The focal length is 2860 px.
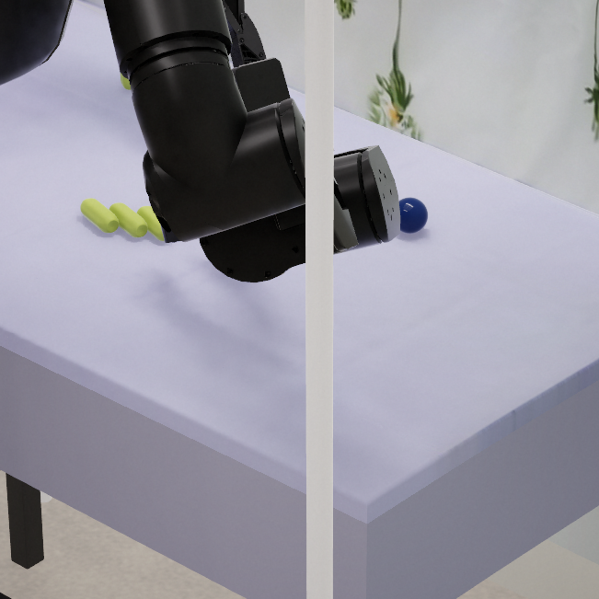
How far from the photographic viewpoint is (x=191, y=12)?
2.061 meters

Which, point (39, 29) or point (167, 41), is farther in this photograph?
point (39, 29)

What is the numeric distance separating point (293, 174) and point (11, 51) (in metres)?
0.370

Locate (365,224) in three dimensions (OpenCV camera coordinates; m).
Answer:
(0.053, -0.061, 2.307)

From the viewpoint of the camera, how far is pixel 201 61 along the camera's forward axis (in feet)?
6.736

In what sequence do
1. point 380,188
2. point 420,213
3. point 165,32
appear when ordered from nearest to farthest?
point 165,32, point 380,188, point 420,213

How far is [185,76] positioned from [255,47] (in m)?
0.808

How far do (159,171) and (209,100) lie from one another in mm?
68

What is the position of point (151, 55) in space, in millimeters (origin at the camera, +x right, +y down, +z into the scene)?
(-107, -176, 2057)

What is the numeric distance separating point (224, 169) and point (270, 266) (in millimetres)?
124

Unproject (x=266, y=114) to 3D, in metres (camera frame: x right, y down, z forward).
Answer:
(-0.024, -0.134, 2.069)

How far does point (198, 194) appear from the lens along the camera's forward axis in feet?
6.782

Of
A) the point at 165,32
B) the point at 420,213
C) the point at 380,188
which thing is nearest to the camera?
the point at 165,32

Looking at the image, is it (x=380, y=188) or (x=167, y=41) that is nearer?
(x=167, y=41)

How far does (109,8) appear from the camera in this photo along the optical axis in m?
2.090

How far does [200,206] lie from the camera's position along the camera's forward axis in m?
2.070

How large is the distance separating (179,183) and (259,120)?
0.241ft

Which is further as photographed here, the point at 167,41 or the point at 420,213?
the point at 420,213

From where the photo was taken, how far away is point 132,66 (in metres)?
2.071

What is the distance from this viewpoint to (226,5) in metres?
2.840

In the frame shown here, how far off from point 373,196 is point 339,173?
0.035 m

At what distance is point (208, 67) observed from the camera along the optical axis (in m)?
2.053

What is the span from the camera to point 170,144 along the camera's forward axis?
2.053 m
